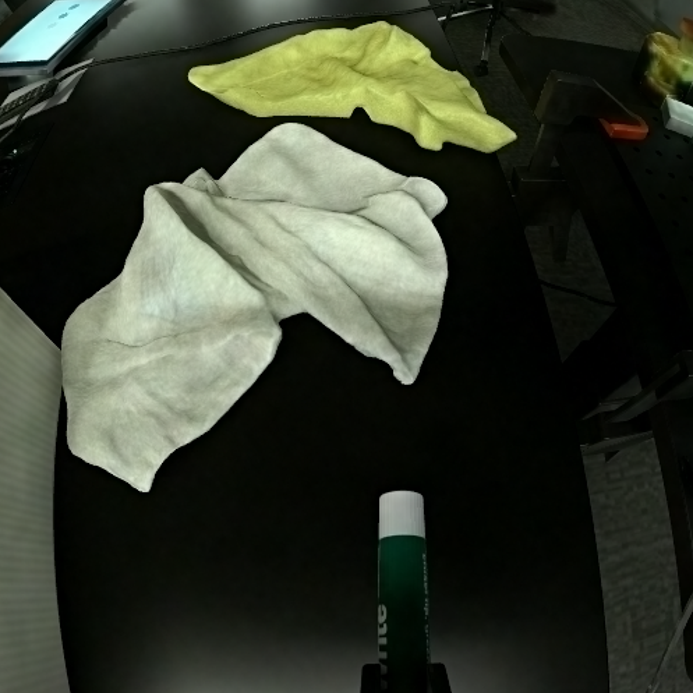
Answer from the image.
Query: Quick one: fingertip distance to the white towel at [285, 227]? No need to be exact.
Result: ~11in
